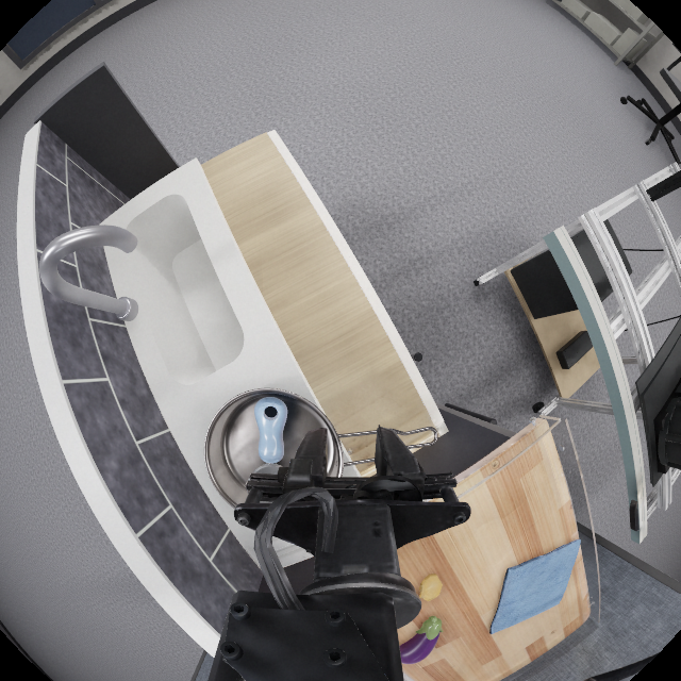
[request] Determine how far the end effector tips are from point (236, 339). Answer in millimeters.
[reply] roughly 199 millimeters
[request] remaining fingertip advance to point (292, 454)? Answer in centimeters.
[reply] roughly 3.7 centimeters
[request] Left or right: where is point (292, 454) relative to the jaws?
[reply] left
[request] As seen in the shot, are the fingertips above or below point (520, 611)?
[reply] above
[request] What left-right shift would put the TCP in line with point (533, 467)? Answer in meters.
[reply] right 0.170 meters
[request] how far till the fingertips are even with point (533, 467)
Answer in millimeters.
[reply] roughly 37 millimeters
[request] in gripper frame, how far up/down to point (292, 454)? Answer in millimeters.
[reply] down 33 millimeters
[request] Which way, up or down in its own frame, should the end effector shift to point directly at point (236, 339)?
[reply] up
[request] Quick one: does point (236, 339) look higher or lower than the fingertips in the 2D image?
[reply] higher
